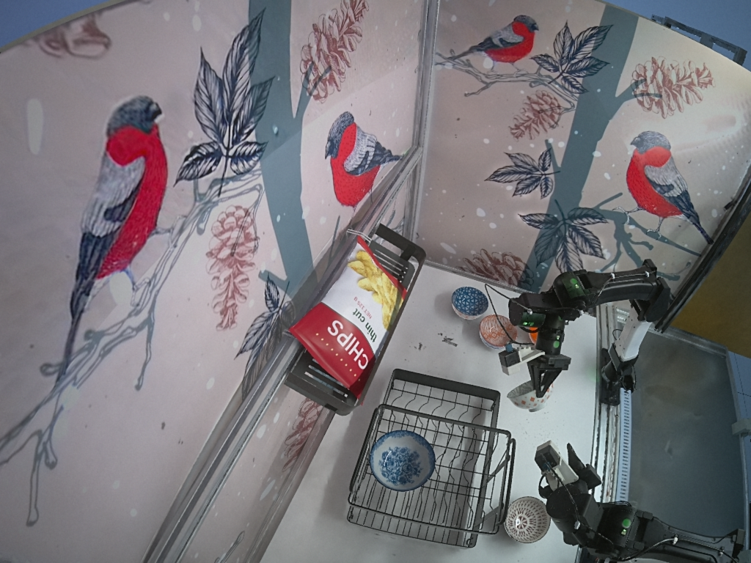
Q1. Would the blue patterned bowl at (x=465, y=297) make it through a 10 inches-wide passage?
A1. yes

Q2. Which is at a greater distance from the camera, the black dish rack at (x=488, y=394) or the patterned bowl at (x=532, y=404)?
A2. the black dish rack

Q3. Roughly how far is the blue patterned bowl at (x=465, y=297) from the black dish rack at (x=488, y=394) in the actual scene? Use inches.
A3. 14.0 inches

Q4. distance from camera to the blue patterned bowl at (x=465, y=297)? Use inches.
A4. 47.3 inches

